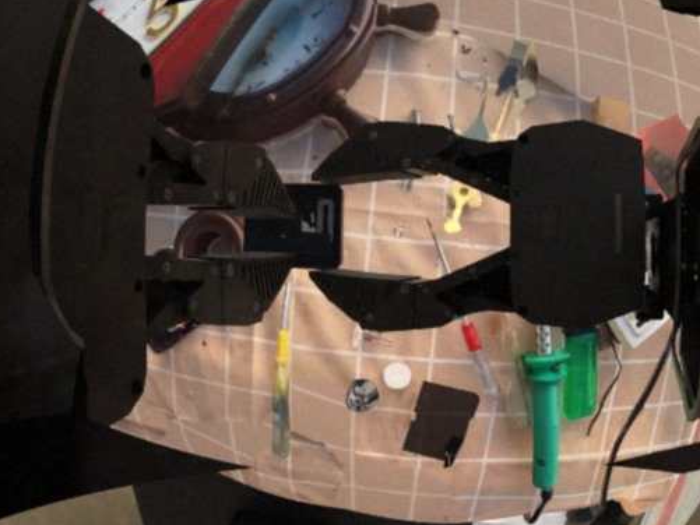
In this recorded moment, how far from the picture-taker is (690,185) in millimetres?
62

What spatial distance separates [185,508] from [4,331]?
0.707 metres

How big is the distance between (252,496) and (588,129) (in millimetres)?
612

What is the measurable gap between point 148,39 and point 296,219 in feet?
0.552

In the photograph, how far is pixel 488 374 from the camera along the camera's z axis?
0.791 feet

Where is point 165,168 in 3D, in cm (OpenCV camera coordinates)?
(-6.0, -2.8, 11.1)

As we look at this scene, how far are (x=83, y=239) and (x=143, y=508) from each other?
0.740 metres

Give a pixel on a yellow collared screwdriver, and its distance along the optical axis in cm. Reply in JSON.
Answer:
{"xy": [281, 365], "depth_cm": 25.8}

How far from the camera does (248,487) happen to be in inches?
19.80

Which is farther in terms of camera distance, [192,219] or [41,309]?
[192,219]

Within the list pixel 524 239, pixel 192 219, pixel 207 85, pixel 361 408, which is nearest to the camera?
pixel 524 239

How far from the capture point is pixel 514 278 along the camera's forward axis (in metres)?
0.140

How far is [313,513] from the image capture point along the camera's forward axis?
493 mm

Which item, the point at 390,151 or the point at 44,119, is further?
the point at 390,151

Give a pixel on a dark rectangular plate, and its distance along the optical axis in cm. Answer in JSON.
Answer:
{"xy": [445, 409], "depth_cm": 25.6}

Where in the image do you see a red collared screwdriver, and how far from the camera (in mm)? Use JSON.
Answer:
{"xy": [482, 366], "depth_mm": 242}

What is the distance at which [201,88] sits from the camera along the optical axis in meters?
0.199

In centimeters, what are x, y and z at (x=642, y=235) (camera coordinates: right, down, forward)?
(10.2, -0.7, 10.7)

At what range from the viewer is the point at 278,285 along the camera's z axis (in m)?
0.189

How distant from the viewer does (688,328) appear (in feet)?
0.211

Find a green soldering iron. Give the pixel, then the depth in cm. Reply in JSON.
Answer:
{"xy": [544, 472], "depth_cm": 22.9}
